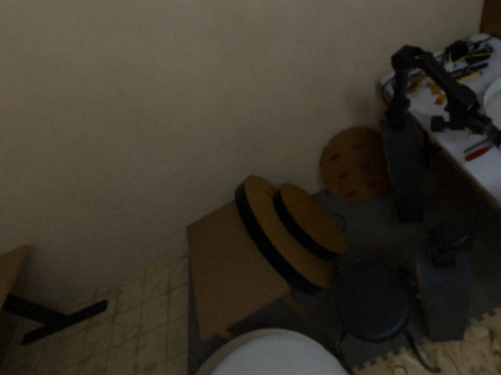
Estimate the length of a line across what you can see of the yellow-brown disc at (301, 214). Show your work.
True size: about 49.7 cm
Opposite edges: (276, 189), (341, 255)
Size in pixels = sqrt((341 - 276)^2 + (255 - 189)^2) = 93 px
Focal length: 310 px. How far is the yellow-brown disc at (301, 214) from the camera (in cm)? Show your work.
Depth = focal length * true size / size in pixels = 310 * 49.7 / 93 = 165.7 cm
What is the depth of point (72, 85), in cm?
134.8
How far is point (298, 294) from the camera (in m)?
1.773
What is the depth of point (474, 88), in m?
1.394
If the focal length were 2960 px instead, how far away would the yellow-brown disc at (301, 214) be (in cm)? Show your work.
Depth = focal length * true size / size in pixels = 2960 * 49.7 / 93 = 1581.8 cm
